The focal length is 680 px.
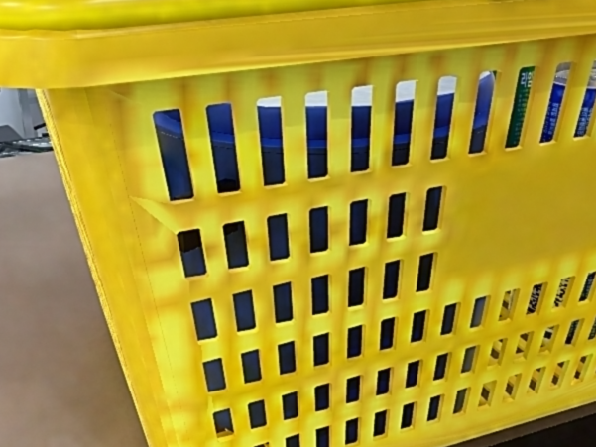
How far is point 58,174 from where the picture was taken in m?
0.606

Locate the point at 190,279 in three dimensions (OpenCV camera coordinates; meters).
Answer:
(-0.031, 0.016, 0.194)

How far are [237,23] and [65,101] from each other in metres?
0.045

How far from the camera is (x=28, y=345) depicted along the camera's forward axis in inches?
14.08

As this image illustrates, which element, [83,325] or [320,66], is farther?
[83,325]

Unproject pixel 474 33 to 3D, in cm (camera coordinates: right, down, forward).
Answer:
(4.4, -4.7, 17.3)

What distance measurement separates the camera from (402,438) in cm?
27.4

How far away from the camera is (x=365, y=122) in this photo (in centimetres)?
23.7

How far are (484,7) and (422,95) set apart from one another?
1.21 inches

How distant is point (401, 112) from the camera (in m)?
0.240

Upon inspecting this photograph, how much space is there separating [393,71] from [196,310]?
13.9 cm

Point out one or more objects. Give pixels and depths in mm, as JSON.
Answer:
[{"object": "yellow shopping basket", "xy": [178, 38], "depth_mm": 143}]

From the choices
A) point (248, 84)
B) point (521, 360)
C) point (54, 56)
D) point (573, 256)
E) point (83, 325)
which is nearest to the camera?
point (54, 56)

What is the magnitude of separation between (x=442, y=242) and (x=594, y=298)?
0.086 meters

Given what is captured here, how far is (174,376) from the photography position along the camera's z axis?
0.209m

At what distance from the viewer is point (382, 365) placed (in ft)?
0.808

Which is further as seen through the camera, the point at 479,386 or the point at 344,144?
the point at 479,386

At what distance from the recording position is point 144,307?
0.631ft
